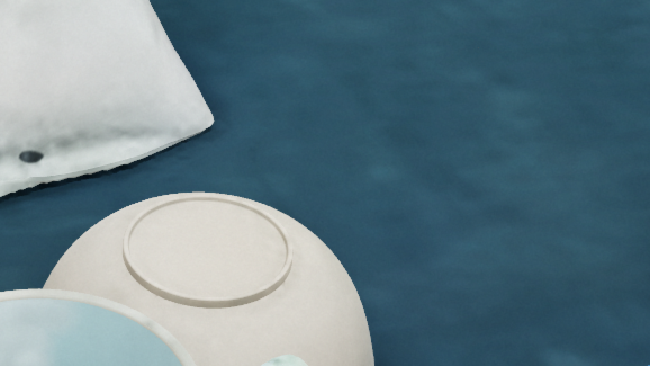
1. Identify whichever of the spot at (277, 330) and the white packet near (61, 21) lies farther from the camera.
The white packet near (61, 21)
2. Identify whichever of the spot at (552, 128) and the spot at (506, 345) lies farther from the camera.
The spot at (552, 128)
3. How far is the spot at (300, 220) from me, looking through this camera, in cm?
69.7 cm
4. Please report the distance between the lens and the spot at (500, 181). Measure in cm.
72.8 cm
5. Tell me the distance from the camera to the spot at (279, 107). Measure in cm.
75.4 cm
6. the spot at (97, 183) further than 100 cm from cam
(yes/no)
No
